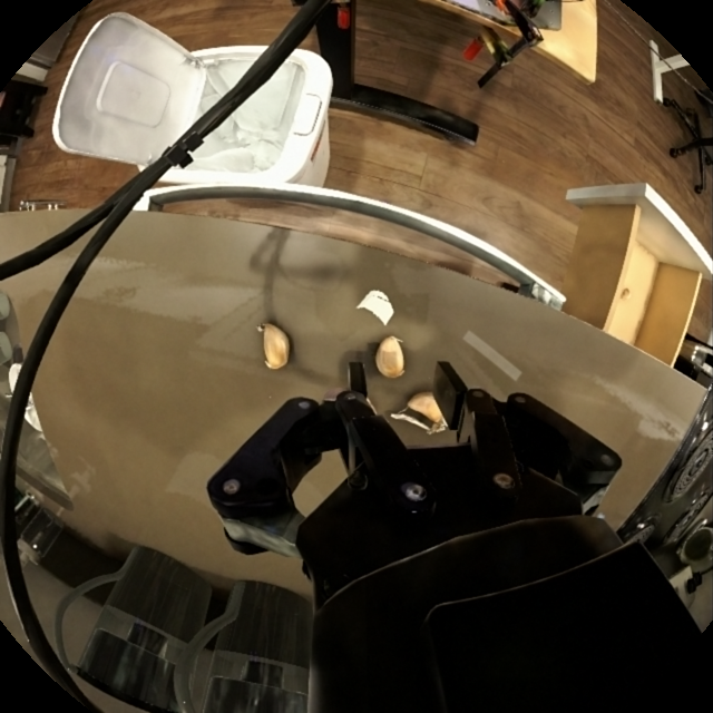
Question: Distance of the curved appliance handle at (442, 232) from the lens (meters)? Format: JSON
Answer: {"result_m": 0.285}

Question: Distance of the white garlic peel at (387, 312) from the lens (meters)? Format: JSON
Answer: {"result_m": 0.208}

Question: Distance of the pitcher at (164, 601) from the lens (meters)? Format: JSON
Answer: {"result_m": 0.268}

